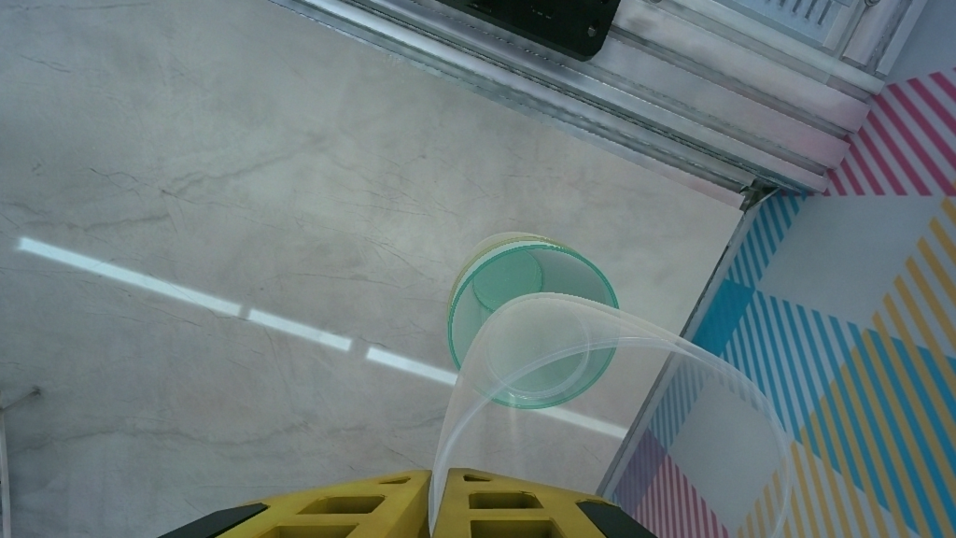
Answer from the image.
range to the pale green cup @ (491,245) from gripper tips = 110 mm.
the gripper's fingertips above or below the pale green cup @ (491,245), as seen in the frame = Below.
